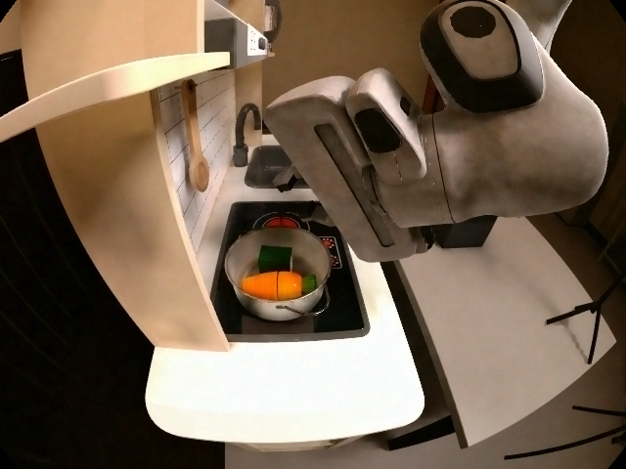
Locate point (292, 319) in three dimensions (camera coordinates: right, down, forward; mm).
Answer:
(-23, 98, 286)

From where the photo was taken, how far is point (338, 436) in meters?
0.190

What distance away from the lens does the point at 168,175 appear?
0.404ft

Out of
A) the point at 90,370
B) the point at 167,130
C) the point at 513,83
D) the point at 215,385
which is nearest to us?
the point at 513,83

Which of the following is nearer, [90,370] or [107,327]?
[90,370]

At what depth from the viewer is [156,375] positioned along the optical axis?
214 millimetres

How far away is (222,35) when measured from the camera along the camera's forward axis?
0.322ft

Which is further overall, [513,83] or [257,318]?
[257,318]

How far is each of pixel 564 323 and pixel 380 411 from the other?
1.897 ft

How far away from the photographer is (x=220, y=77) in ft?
1.431

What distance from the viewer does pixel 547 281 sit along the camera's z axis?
502mm

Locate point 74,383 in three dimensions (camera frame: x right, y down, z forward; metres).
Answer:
(-0.855, 0.536, 0.541)

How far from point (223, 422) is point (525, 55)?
36.9 cm

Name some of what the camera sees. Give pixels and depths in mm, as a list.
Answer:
- tap spout (241, 124): 532 mm
- silver pot (318, 253): 325 mm
- wooden spoon (190, 101): 250 mm

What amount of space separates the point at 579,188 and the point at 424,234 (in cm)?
15.7

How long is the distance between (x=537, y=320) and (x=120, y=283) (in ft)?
2.366

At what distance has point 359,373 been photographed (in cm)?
24.2

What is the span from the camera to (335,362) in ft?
0.827
